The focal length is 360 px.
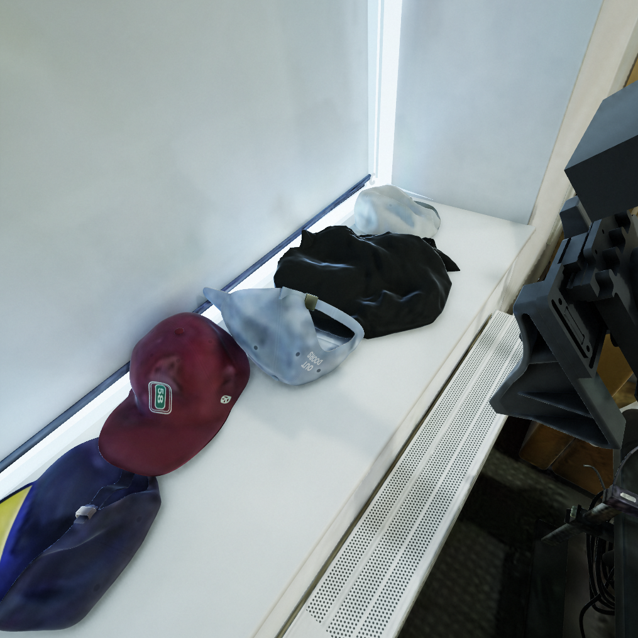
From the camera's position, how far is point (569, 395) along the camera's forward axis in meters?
0.209

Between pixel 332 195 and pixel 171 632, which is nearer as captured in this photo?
pixel 171 632

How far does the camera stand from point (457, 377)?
758 millimetres

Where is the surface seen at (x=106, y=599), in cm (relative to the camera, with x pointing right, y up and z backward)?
(-23.7, -31.4, -40.3)

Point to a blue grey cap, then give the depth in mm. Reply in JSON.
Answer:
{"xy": [271, 317], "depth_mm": 523}

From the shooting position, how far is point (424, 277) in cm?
67.0

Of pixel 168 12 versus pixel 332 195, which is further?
pixel 332 195

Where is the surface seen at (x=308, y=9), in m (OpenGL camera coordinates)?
(-0.019, 0.537, -0.627)

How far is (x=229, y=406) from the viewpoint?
55.9 cm

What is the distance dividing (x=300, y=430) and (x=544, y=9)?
0.784m

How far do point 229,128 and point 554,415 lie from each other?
1.947 ft

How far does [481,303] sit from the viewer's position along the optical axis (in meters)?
0.663

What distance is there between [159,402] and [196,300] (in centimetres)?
20.6

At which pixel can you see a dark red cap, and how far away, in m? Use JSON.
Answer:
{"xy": [183, 371], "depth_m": 0.510}

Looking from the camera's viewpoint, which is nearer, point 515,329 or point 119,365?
point 119,365

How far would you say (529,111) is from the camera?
2.267 ft

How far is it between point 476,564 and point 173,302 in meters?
1.085

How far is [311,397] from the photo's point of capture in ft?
1.838

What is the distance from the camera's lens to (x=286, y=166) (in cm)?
72.4
